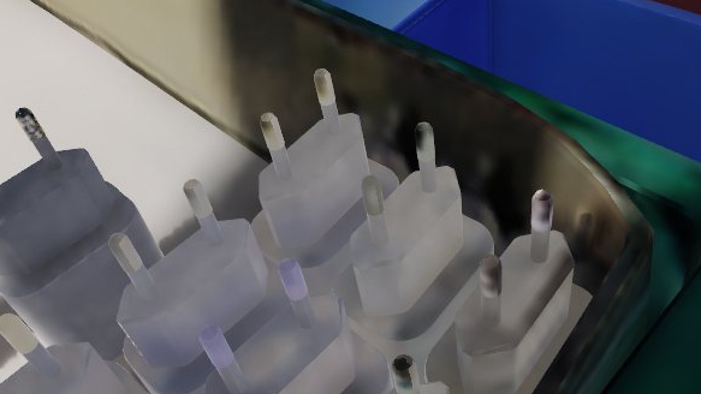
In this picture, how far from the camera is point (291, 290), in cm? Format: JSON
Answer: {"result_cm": 13.1}
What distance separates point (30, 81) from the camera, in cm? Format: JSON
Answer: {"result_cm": 31.7}
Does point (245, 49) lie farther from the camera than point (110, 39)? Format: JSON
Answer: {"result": false}
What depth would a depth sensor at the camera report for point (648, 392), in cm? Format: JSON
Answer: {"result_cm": 12.1}
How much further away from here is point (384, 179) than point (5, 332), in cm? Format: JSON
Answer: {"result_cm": 6.3}
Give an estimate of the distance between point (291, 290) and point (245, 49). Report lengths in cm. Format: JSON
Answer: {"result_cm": 12.5}
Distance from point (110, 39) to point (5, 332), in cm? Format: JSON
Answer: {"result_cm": 20.3}
